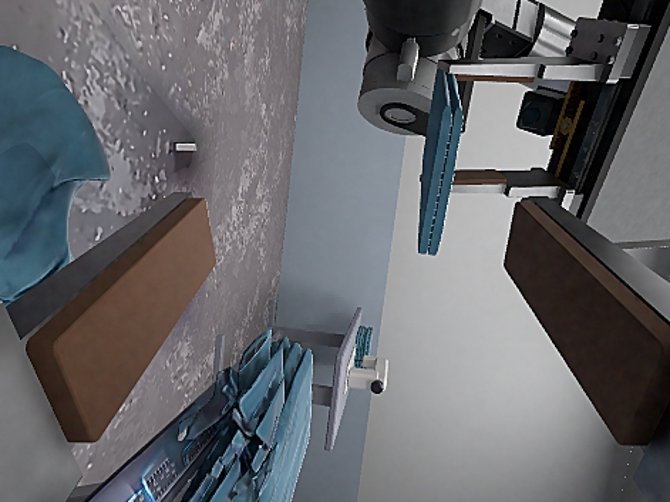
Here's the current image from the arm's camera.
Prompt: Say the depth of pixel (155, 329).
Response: 6.4 centimetres

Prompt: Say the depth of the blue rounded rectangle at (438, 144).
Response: 13.9 centimetres

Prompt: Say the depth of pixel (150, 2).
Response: 147.4 centimetres

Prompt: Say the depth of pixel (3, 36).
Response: 99.6 centimetres

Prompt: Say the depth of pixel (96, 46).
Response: 126.3 centimetres

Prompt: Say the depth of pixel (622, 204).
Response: 23.9 centimetres

